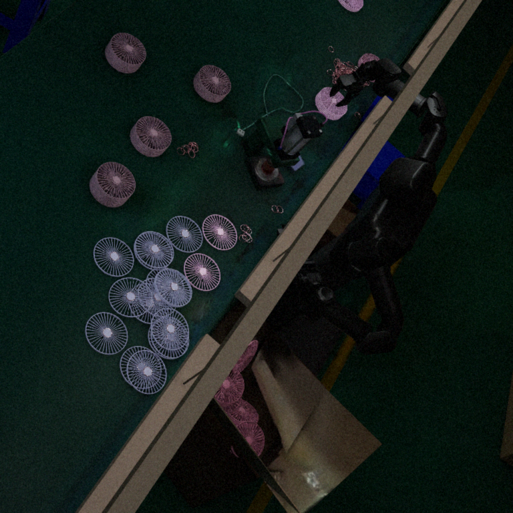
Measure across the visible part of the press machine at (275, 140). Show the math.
Real size ≈ 21.2 cm
Endpoints: (255, 124), (299, 159)
Size in the image = √((299 − 255)² + (159 − 124)²) = 56 px
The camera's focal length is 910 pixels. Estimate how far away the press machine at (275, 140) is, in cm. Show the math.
Depth = focal length × real size ÷ size in the image = 910 × 21.2 ÷ 56 = 344.5 cm
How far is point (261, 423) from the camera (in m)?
3.433
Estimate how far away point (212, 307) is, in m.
3.110
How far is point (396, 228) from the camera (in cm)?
309.1
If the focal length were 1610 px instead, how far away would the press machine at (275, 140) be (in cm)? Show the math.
Depth = focal length × real size ÷ size in the image = 1610 × 21.2 ÷ 56 = 609.5 cm
